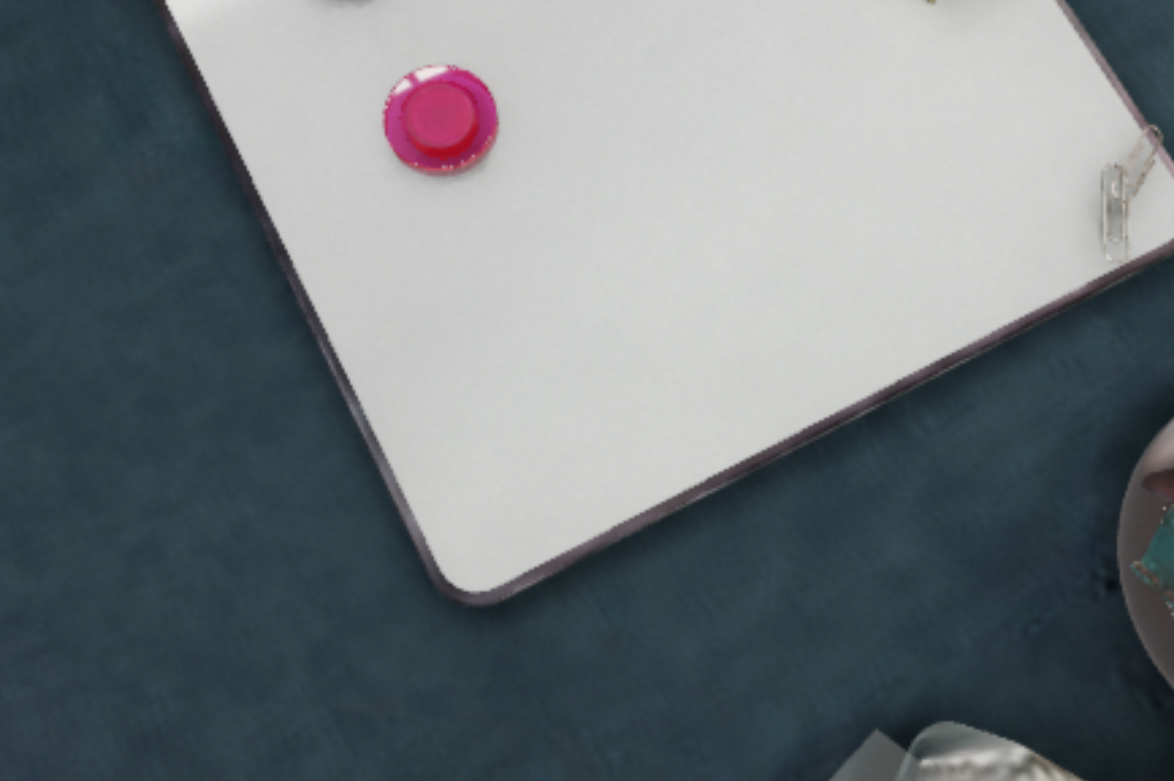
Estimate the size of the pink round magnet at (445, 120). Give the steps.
Actual size ~ 3.0 cm
Opposite edges: (382, 120), (498, 120)
Size in the image = 498 - 382 = 116 px
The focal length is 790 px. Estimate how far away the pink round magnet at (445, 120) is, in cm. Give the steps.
Depth = focal length * actual size / size in the image = 790 * 3.0 / 116 = 20.4 cm
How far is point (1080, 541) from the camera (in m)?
0.202
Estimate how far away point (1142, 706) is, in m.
0.196
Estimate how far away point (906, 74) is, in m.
0.215
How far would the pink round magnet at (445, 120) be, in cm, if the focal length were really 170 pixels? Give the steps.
Depth = focal length * actual size / size in the image = 170 * 3.0 / 116 = 4.4 cm
